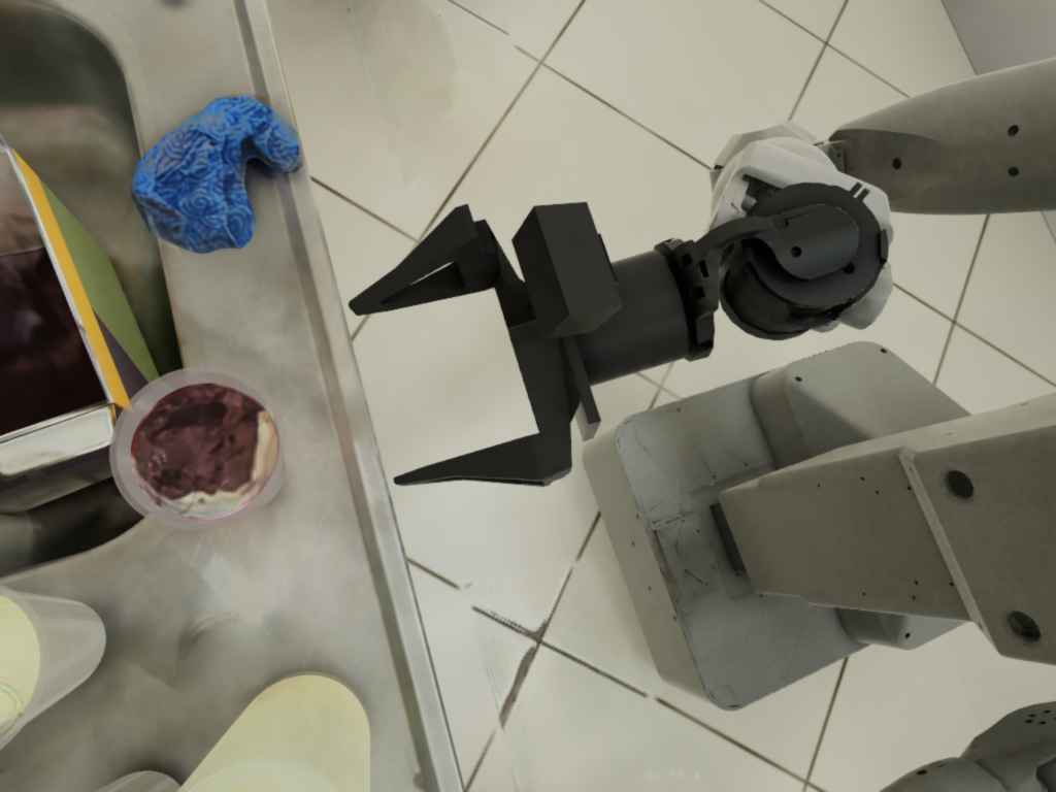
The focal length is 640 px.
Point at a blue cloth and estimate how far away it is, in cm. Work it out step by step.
Position in the image: (187, 209)
Endpoints: (169, 242), (257, 100)
Apparent span = √((257 − 169)² + (242 − 100)²) = 167 px
Real span ≈ 11.5 cm
Distance from the camera = focal length × real span / apparent span = 640 × 11.5 / 167 = 44.1 cm
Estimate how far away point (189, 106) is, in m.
0.464
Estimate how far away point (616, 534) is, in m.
1.192
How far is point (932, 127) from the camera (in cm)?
53.2
